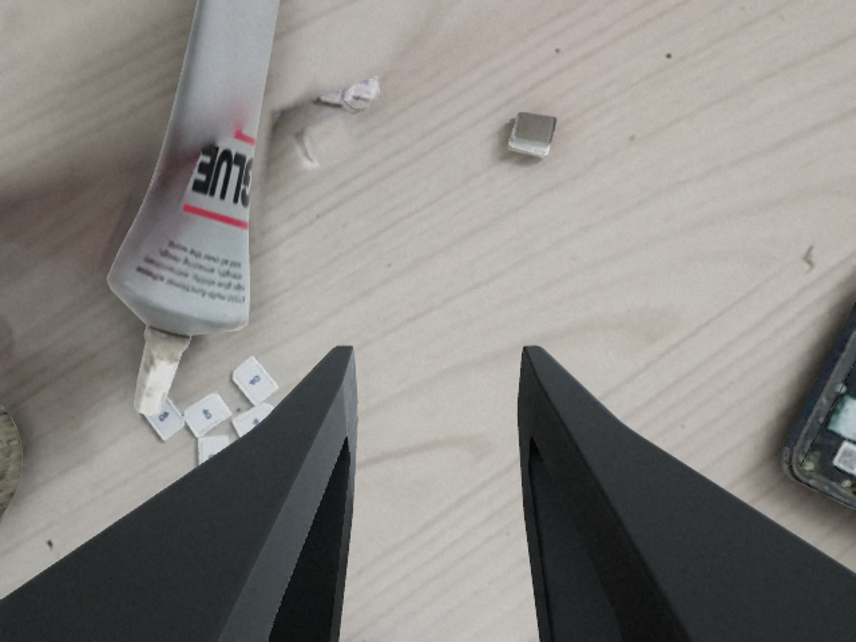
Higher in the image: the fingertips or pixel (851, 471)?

In the image, the fingertips appear higher than pixel (851, 471).

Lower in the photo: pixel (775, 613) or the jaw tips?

Pixel (775, 613) is lower in the photo.

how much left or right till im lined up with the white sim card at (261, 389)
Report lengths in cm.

Probably 5.0 centimetres left.

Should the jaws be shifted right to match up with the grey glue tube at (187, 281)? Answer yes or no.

No.

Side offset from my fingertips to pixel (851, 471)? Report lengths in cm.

Best guess: 11.4 centimetres right.

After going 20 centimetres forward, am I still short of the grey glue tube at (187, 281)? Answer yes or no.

No.

